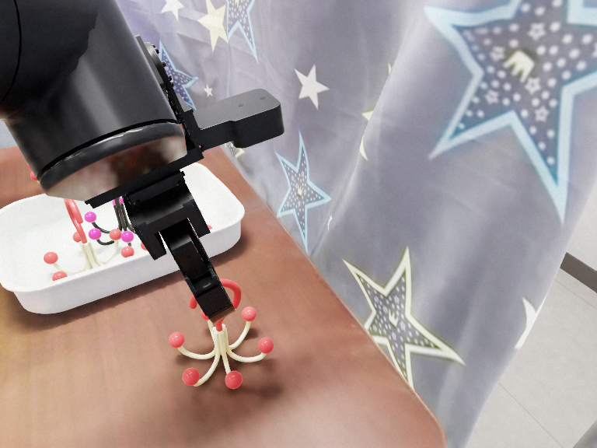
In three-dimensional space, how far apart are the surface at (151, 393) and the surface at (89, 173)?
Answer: 37.9 cm.
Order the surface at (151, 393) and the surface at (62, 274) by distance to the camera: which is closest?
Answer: The surface at (151, 393).
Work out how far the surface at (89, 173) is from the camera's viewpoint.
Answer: 20.4 cm.
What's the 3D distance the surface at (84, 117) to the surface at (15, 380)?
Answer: 47.3 cm.
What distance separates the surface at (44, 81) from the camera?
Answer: 17.6 cm.
